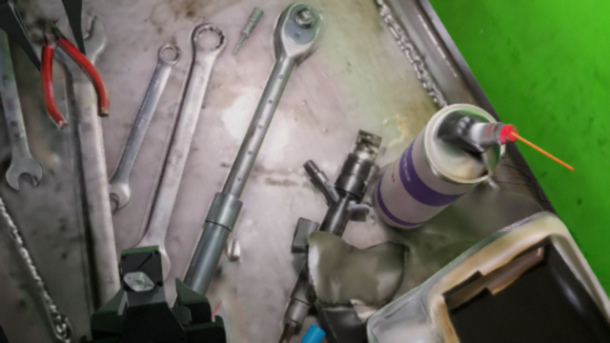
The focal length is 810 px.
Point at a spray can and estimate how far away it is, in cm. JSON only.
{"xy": [456, 161], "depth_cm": 63.1}
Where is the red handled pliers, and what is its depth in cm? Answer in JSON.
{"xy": [53, 33], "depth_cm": 73.3}
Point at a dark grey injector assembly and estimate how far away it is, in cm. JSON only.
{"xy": [348, 187], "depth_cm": 80.2}
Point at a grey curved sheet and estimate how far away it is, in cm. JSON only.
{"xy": [327, 263], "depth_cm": 77.8}
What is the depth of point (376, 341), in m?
0.752
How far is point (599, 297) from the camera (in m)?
0.730
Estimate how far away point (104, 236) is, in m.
0.778
